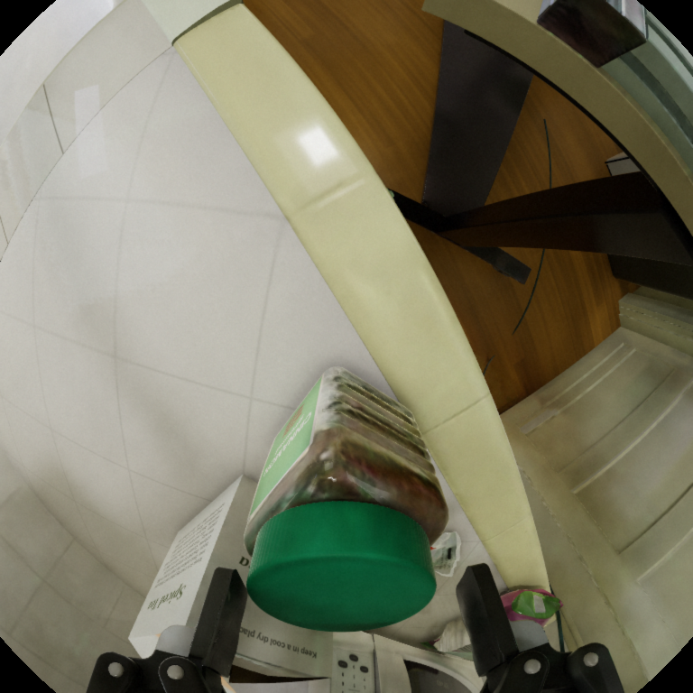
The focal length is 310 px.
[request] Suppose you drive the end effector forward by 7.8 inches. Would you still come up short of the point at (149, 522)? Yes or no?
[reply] No
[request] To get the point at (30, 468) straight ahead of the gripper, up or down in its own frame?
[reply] down
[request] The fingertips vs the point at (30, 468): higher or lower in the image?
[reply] Lower
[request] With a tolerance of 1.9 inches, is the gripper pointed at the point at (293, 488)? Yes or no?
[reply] Yes
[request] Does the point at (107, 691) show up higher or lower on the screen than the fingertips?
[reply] Lower
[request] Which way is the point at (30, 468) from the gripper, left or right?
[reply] left
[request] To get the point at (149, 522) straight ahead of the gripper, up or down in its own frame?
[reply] down
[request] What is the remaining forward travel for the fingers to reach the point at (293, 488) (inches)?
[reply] 0.5
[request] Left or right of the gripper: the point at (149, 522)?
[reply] left
